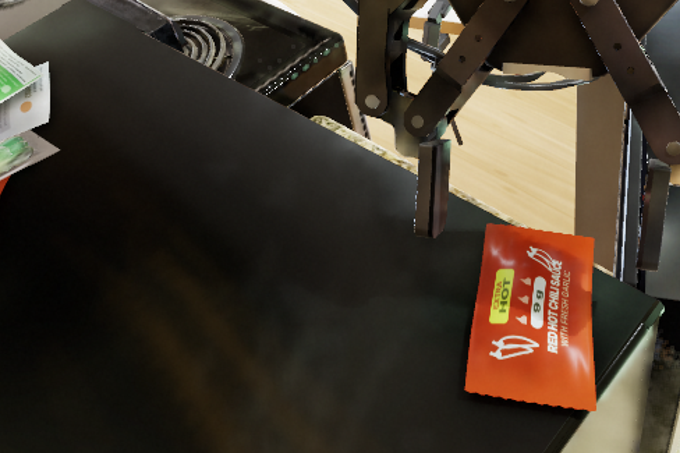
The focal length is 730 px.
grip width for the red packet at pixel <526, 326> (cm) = 4
